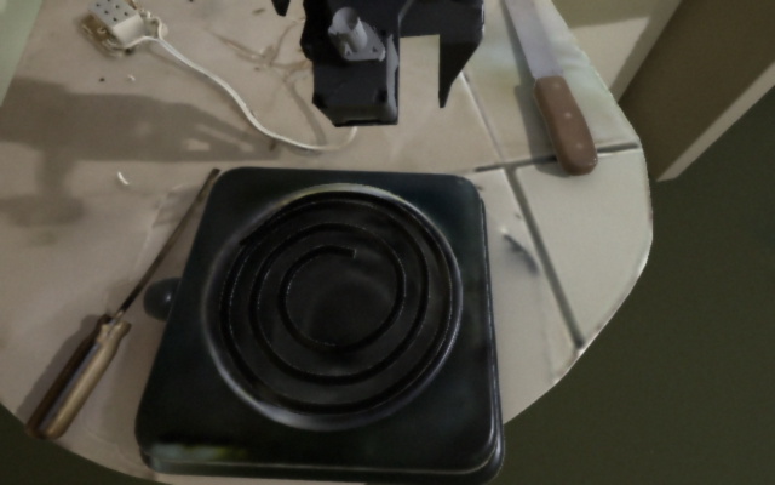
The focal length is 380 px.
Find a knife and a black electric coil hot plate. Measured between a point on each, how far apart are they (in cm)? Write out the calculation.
Knife: at (568, 119), depth ≈ 35.5 cm
Black electric coil hot plate: at (331, 351), depth ≈ 22.1 cm
Offset across the image ≈ 26.9 cm
Depth offset = 35.5 - 22.1 = 13.4 cm
Total distance = sqrt(offset across the image^2 + depth offset^2) = sqrt(26.9^2 + 13.4^2) = 30.1 cm
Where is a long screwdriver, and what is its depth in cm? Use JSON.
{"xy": [87, 372], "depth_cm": 25.7}
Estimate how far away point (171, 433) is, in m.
0.213
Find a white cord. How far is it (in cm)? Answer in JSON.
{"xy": [237, 102], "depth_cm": 38.7}
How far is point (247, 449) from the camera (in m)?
0.209
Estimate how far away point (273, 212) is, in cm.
27.8
